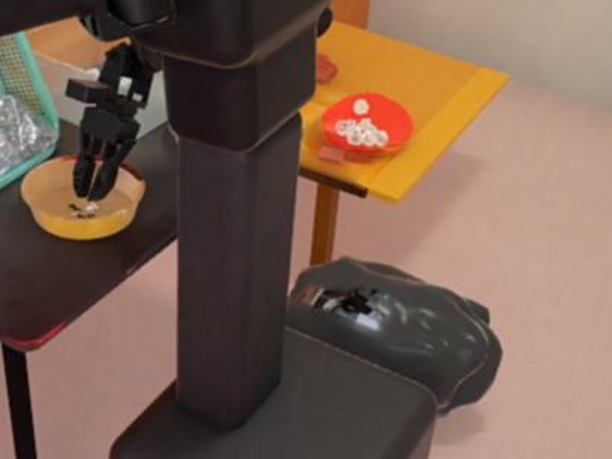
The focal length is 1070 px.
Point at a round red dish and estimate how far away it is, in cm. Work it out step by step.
Pixel: (380, 104)
Edges: (320, 123), (413, 123)
Size in the image = 413 − 320 = 93 px
True size ≈ 22.2 cm
Depth = focal length × true size / size in the image = 1070 × 22.2 / 93 = 255.4 cm
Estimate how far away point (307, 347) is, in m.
2.082
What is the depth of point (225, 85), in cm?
146.6
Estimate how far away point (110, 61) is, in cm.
173.9
